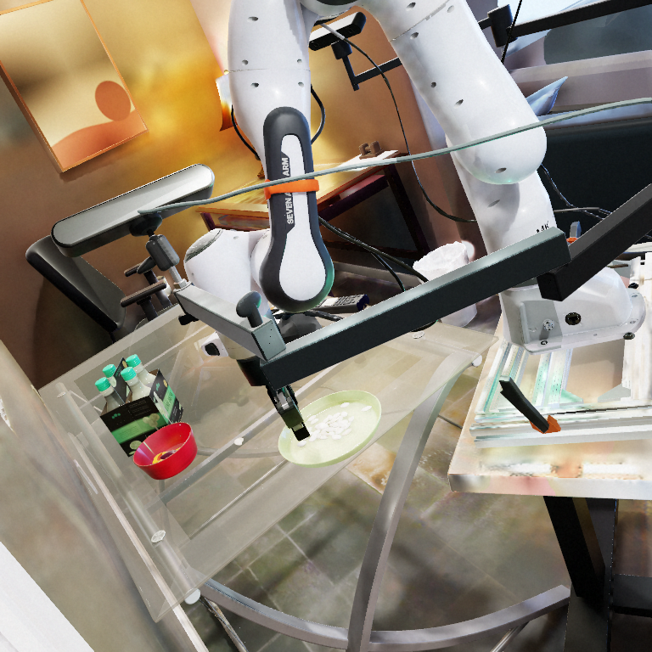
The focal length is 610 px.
Input: Depth-wise, which is further back, the red bowl near (141, 458) or the office chair near (102, 311)?
(A) the red bowl
(B) the office chair
Output: (B)
Input: how far between the green plate near (304, 458) and the red bowl near (141, 458)
(A) 0.201 meters
(B) 0.351 meters
(C) 0.115 meters
Output: (B)
Input: how far the spot at pixel (315, 272) from the office chair near (102, 311)
(A) 3.115 meters
(B) 4.452 meters
(C) 6.364 meters
(D) 2.179 meters
Output: (D)
Input: Say the depth of the green plate near (304, 458).
(A) 0.996 meters
(B) 2.153 meters
Output: (A)
Input: Range to the spot at pixel (525, 266)?
(A) 0.443 meters
(B) 0.283 meters
Output: (A)
Input: Work out how far the spot at pixel (557, 261) is from the camera's viewpoint.
(A) 0.814 meters
(B) 1.491 meters
(C) 0.444 meters
Output: (C)
